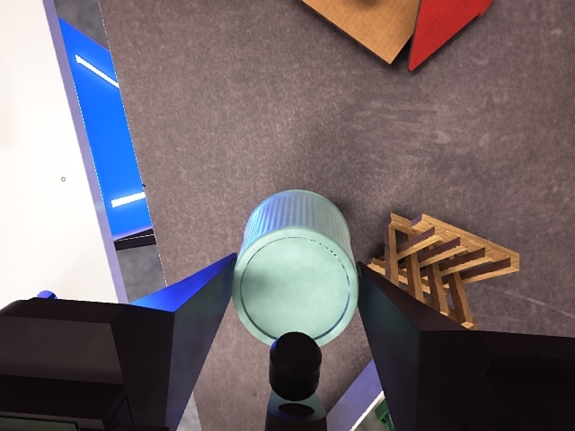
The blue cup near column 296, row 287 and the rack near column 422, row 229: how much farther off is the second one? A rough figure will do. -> 9 cm
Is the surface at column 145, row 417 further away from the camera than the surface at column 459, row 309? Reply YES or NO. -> NO
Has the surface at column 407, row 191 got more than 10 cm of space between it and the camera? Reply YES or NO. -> YES
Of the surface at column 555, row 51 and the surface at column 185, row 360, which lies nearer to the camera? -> The surface at column 185, row 360
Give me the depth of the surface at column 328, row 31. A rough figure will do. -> 25 cm
